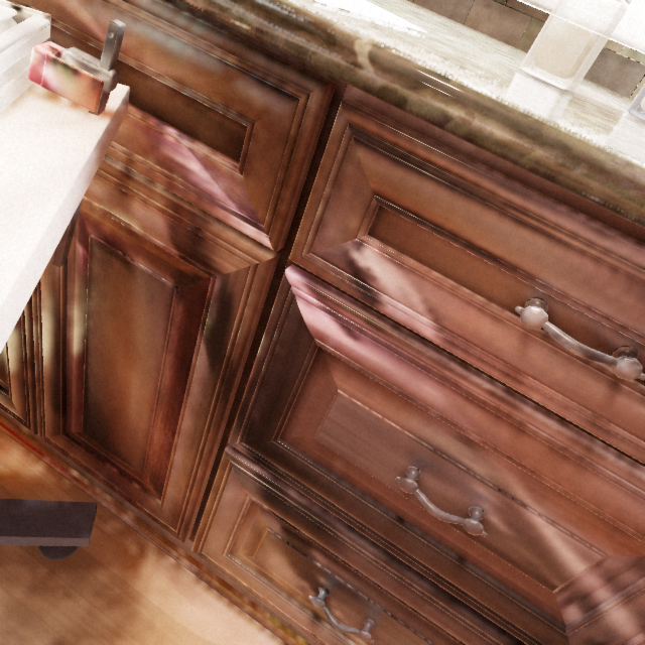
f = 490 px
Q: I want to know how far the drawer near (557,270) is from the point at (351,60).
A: About 0.22 m.
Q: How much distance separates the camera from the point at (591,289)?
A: About 0.37 m.
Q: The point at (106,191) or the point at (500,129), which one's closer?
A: The point at (500,129).
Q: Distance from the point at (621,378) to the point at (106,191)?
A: About 0.52 m.
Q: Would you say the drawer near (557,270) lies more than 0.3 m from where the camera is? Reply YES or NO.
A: YES.
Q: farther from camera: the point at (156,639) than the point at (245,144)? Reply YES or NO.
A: YES.
